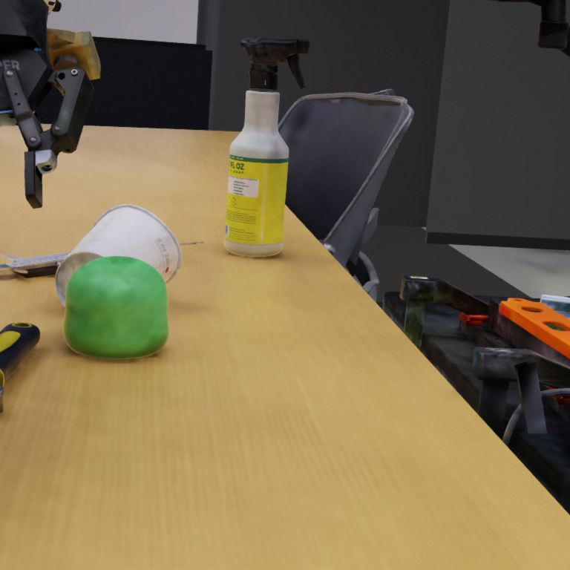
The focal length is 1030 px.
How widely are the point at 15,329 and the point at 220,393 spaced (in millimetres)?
167

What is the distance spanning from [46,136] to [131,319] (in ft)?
0.485

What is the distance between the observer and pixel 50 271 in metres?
1.020

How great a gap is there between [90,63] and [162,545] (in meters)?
0.507

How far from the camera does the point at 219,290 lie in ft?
3.330

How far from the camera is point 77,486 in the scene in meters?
0.551

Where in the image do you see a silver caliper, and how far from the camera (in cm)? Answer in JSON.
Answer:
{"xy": [50, 262], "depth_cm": 102.3}

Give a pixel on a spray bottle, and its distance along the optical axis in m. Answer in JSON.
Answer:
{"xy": [251, 148], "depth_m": 1.158}

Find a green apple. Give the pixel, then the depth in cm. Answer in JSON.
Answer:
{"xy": [129, 301], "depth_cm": 76.0}

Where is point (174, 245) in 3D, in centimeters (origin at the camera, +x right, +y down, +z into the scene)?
(-10.2, -3.7, 95.2)

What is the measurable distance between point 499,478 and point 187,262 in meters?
0.596

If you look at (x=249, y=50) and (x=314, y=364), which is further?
(x=249, y=50)

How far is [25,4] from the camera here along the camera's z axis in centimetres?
78.1

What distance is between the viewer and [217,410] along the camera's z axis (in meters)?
0.682

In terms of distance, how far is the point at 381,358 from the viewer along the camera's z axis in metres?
0.828

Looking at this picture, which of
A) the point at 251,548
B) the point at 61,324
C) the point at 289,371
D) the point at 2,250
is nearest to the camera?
the point at 251,548

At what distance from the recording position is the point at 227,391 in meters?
0.720

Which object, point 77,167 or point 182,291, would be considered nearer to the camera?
point 182,291

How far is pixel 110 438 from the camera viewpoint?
0.620 m

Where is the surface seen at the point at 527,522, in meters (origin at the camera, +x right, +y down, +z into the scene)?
(0.129, 0.126, 0.548)
